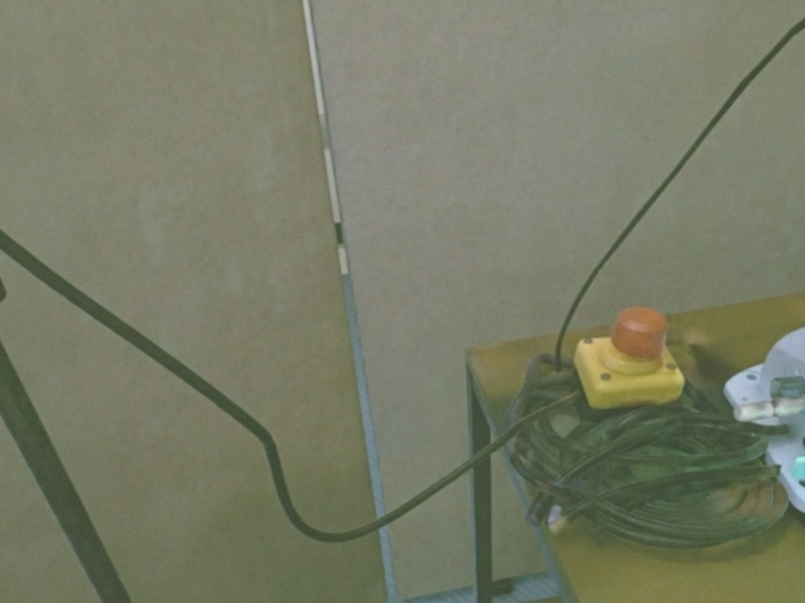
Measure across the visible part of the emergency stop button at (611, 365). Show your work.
Actual size ≈ 8.5 cm
Opposite edges: (571, 376), (669, 351)
Size in pixels = sqrt((669 - 571)^2 + (376 - 351)^2) = 101 px
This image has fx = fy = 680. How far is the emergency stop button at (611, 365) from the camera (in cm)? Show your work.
Depth = focal length * actual size / size in pixels = 680 * 8.5 / 101 = 57.2 cm
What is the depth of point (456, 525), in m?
1.082
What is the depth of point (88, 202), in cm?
57.0
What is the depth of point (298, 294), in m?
0.781
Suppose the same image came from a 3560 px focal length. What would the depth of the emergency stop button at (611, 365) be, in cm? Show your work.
Depth = focal length * actual size / size in pixels = 3560 * 8.5 / 101 = 299.6 cm
